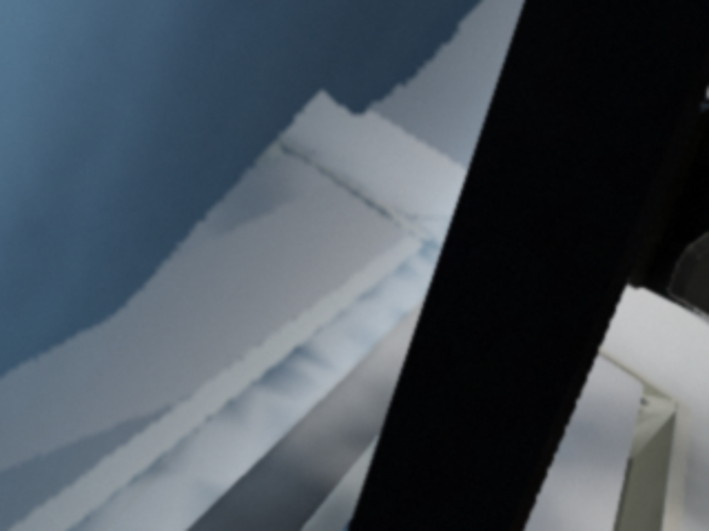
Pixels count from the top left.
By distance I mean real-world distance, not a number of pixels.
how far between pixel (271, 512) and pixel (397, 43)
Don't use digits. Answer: two hundred nine millimetres
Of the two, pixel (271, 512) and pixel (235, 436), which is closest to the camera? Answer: pixel (235, 436)
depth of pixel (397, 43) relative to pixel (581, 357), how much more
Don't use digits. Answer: one hundred millimetres
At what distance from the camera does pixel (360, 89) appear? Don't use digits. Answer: one hundred fifty-nine millimetres
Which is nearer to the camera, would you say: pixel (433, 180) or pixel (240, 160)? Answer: pixel (240, 160)
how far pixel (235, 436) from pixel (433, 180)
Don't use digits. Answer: ninety-four millimetres
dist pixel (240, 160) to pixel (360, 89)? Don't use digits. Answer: thirty-eight millimetres
